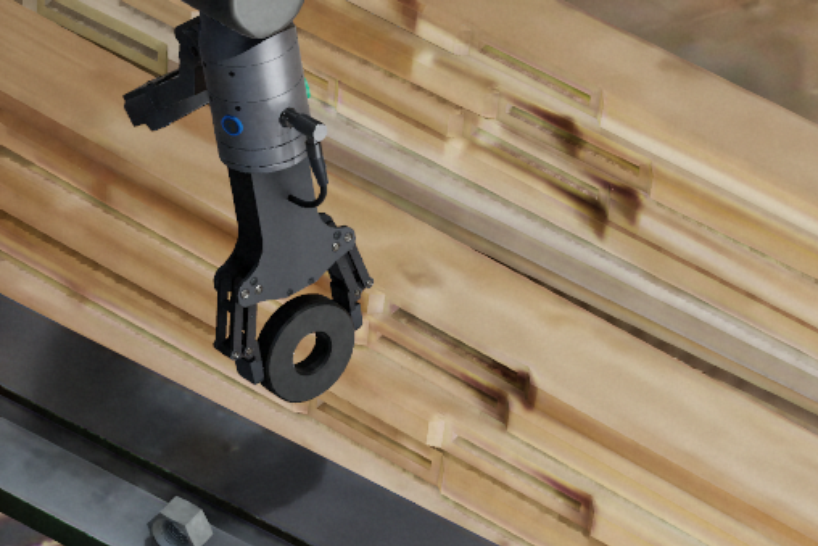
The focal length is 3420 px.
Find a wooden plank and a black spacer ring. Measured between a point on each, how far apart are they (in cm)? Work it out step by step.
Wooden plank: pixel (609, 377), depth ≈ 328.1 cm
Black spacer ring: pixel (313, 384), depth ≈ 210.8 cm
Offset in the image plane ≈ 18.0 cm
Depth offset = 328.1 − 210.8 = 117.3 cm
Distance = √(offset in the image plane² + depth offset²) = √(18.0² + 117.3²) = 118.7 cm
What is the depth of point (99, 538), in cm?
213.8
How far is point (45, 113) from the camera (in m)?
3.46
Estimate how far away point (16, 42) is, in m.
3.54
